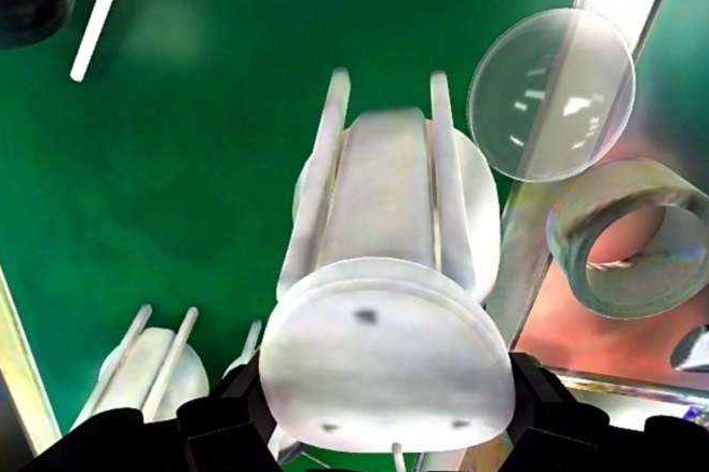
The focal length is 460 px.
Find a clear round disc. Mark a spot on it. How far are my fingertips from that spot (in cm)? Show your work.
Where the fingertips would meet: pixel (390, 377), depth ~ 15.3 cm
Clear round disc: pixel (557, 132), depth ~ 28.5 cm
Ahead = object depth - fingertip depth = 28.5 - 15.3 = 13.2 cm
Right of the fingertips ~ 10.6 cm
Down from the fingertips ~ -13.1 cm
Distance = sqrt(ahead**2 + right**2 + down**2) = sqrt(13.2**2 + 10.6**2 + (-13.1)**2) = 21.4 cm
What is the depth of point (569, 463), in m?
0.078
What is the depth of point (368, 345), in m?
0.114
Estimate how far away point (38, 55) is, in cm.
31.8
